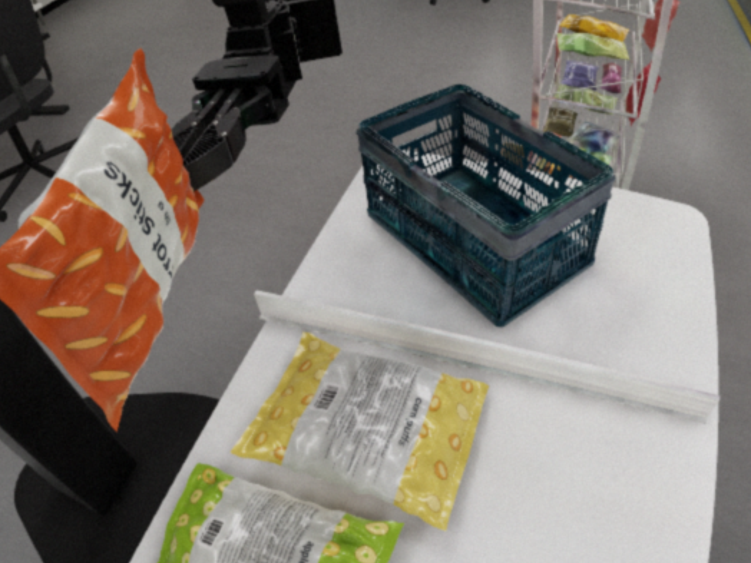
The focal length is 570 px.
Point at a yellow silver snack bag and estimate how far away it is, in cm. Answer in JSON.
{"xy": [369, 403], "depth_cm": 58.9}
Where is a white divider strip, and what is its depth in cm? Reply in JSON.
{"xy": [571, 380], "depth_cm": 63.1}
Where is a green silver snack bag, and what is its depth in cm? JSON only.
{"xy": [230, 530], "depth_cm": 51.7}
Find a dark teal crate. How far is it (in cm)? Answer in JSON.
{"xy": [465, 212], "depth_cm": 63.5}
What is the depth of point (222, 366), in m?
1.683
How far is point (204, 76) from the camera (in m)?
0.488
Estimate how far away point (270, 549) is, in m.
0.501
